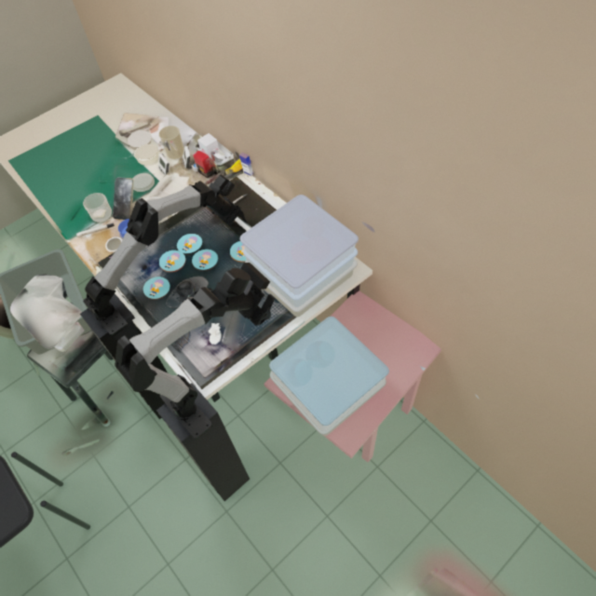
Can you estimate how wide the plastic bag at 47,318 actually is? Answer in meters. Reply in plain English.
To fit around the plastic bag at 47,318, the fingers should spread 0.21 m.
Estimate the actual length of the plastic bag at 47,318. Answer in meters. Reply in plain English.
End to end, the plastic bag at 47,318 spans about 0.29 m.
What's the distance to the plastic bag at 47,318 from the camera position? Answer in meters. Reply in plain English.
The scene depth at the plastic bag at 47,318 is 2.11 m.
